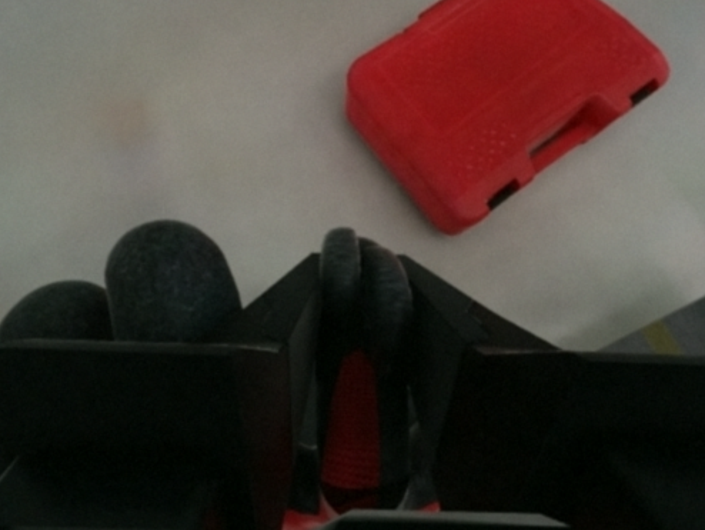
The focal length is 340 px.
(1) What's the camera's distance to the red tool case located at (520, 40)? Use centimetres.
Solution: About 34.8 cm.
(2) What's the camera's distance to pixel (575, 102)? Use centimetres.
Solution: About 33.9 cm.
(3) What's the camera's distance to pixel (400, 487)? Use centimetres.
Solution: About 8.9 cm.
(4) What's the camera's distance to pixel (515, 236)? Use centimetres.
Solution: About 38.5 cm.
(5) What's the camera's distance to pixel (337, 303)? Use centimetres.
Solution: About 8.2 cm.
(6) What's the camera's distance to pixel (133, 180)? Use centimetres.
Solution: About 36.4 cm.
